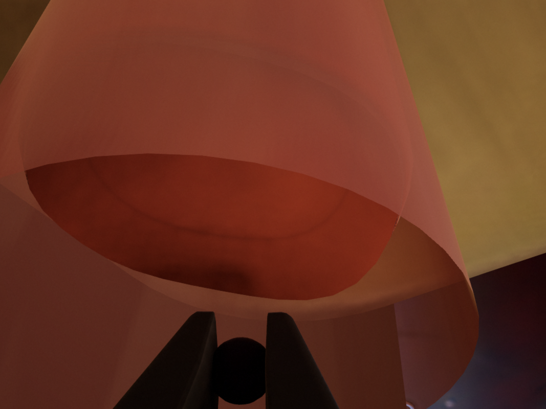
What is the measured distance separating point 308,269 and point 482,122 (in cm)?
5.2

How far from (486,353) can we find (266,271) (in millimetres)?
1548

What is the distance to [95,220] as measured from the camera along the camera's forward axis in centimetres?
10.6

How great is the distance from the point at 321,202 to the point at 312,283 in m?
0.014

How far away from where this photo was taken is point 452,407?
5.748ft

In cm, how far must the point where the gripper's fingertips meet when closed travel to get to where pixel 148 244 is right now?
2.9

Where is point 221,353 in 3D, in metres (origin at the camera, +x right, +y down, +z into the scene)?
(-0.007, 0.020, 0.087)

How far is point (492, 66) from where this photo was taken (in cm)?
12.1

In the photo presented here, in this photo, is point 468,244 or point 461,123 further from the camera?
point 468,244

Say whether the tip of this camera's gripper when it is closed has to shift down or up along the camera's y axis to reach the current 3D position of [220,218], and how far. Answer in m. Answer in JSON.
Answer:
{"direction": "up", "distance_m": 0.018}

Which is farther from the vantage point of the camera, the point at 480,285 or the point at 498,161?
the point at 480,285

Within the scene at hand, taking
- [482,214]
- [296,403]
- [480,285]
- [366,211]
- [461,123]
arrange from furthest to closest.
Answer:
[480,285], [482,214], [461,123], [366,211], [296,403]

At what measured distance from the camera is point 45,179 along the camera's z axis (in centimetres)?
9.5

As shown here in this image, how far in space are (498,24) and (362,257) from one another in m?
0.050

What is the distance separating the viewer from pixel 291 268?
11.1cm

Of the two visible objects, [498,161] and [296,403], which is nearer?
[296,403]

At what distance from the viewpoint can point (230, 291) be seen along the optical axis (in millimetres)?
115

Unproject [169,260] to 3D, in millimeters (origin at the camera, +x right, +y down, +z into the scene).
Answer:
(-18, 10, 114)

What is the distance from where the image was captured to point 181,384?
68mm

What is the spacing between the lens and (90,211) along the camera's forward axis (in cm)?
10.5

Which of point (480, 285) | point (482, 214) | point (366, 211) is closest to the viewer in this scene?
point (366, 211)

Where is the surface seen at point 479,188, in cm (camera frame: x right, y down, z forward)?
(4.7, -0.4, 14.6)

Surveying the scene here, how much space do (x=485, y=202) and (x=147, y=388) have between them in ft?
0.347

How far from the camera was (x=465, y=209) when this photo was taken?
0.496 feet

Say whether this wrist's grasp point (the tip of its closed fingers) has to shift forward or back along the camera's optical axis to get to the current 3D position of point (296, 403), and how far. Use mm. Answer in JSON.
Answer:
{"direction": "back", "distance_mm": 30}

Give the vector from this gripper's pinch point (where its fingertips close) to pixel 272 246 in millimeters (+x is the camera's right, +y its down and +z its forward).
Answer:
(4, -13, 19)
